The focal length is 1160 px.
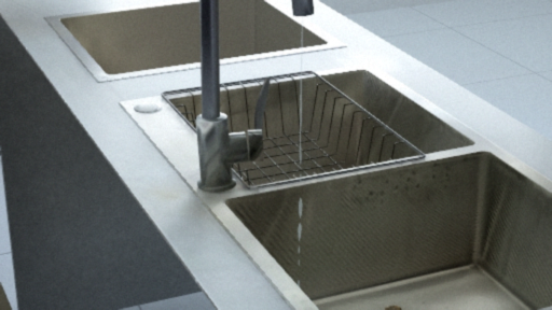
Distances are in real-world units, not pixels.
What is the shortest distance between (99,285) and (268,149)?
97.2 cm

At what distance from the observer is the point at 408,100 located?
1.752 meters

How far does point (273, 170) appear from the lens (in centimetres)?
187.4

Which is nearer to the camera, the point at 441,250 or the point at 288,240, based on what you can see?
the point at 288,240

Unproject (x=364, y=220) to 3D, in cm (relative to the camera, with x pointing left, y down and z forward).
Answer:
(-11.7, 8.6, 152.9)

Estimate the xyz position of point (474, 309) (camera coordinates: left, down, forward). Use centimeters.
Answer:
(-25.9, 20.2, 151.2)

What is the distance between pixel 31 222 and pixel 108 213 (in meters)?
0.173

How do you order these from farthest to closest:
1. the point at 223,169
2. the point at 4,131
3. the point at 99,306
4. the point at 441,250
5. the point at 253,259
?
the point at 99,306
the point at 4,131
the point at 441,250
the point at 223,169
the point at 253,259

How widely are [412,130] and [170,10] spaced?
2.176 ft

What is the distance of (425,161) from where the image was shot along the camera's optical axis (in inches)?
60.39

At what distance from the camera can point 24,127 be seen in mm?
2470

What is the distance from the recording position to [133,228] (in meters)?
2.666

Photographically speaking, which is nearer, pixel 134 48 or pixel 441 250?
pixel 441 250

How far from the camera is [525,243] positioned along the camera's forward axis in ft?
4.975

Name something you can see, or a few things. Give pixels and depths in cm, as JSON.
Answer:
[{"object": "grey gooseneck faucet", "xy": [215, 165], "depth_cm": 144.0}]

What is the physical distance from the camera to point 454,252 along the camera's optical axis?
161.1 centimetres

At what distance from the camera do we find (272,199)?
1.460m

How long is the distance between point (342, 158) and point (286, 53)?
202mm
